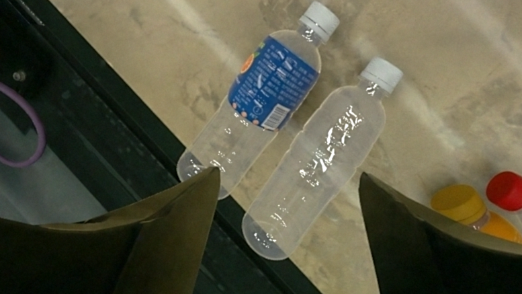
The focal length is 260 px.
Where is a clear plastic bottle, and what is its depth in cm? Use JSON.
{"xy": [337, 148], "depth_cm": 21.7}
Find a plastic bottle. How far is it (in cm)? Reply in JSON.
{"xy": [296, 54], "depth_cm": 21.6}
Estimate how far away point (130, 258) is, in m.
0.07
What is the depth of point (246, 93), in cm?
22.6
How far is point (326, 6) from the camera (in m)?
0.26
